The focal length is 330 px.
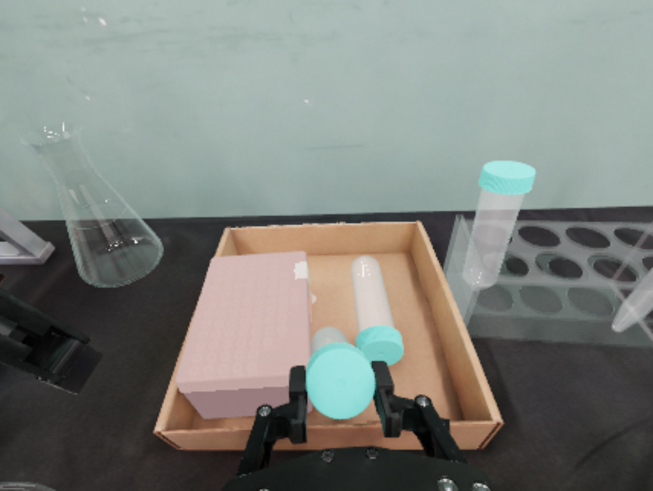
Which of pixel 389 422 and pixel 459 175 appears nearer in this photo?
pixel 389 422

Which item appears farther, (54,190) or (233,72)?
(54,190)

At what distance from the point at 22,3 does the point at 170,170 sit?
1.062ft

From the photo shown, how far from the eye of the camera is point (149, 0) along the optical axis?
512 millimetres

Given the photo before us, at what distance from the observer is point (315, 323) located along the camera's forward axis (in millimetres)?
293

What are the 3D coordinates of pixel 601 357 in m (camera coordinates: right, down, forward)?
(0.210, 0.087, 0.263)

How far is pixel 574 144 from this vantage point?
658 millimetres

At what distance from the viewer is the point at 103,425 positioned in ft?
0.744

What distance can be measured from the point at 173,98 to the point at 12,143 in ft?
1.218

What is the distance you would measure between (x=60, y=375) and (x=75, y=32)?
0.662 m

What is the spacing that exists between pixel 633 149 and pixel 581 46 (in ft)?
0.809

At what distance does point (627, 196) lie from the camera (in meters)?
0.730

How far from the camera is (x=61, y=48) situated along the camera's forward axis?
55.2 cm

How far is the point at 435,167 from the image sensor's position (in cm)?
68.9

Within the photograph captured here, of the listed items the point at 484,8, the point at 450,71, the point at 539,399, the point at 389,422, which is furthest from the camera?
the point at 450,71

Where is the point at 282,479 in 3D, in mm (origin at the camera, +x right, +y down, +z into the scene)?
(-15, 80, 110)

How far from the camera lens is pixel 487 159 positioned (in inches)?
26.71
